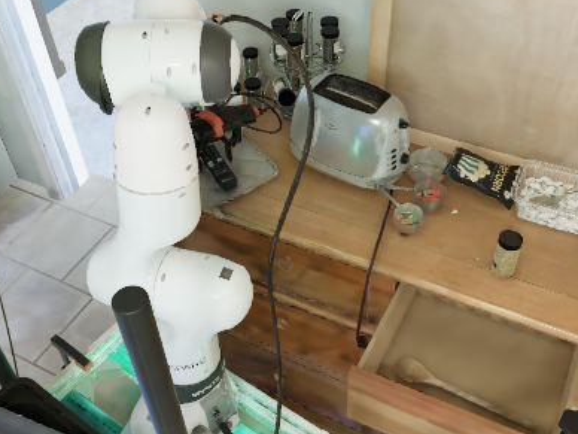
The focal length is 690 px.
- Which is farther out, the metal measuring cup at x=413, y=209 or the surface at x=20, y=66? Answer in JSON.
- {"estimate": "surface at x=20, y=66"}
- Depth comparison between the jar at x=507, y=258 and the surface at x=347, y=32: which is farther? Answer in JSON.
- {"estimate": "surface at x=347, y=32"}
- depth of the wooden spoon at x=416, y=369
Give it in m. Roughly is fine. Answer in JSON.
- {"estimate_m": 1.5}
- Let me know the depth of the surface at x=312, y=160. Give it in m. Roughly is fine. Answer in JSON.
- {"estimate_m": 1.6}
